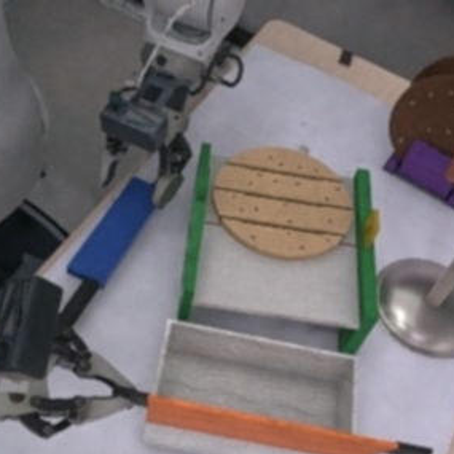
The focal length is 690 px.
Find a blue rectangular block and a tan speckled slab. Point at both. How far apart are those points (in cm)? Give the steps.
Blue rectangular block: pixel (107, 241), depth ≈ 84.2 cm
Tan speckled slab: pixel (287, 190), depth ≈ 83.1 cm
Gap in the image plane ≈ 22.7 cm
Depth gap = 84.2 - 83.1 = 1.1 cm
Total distance = √(gap in the image plane² + depth gap²) = √(22.7² + 1.1²) = 22.7 cm
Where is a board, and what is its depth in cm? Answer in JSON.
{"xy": [222, 260], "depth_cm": 77.3}
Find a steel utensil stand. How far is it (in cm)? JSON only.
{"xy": [410, 303], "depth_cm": 86.0}
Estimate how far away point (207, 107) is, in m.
1.018
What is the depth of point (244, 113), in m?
1.022
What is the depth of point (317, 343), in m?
0.826
